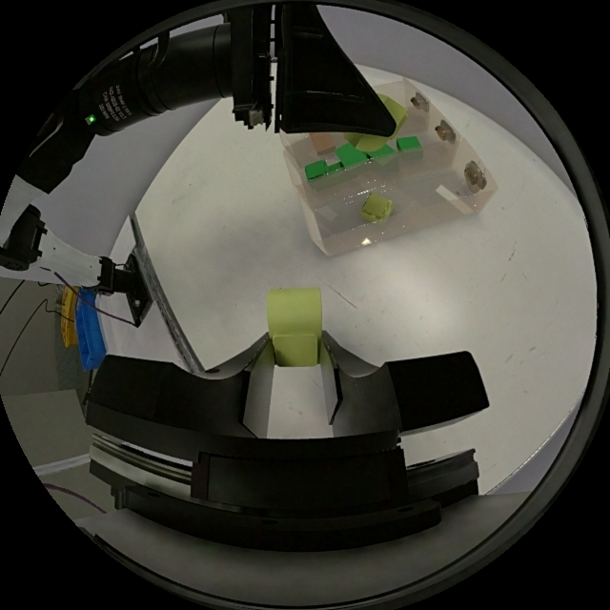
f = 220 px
- Does the small yellow green toy brick at (375, 212) appear deeper in the image than pixel (188, 294)?
- No
- Does the clear container at (455, 181) appear deeper in the image than pixel (73, 303)?
- No
- Does pixel (377, 337) appear deeper in the image than pixel (333, 352)?
- Yes
- Does pixel (533, 226) appear deeper in the image than pixel (318, 332)?
- Yes
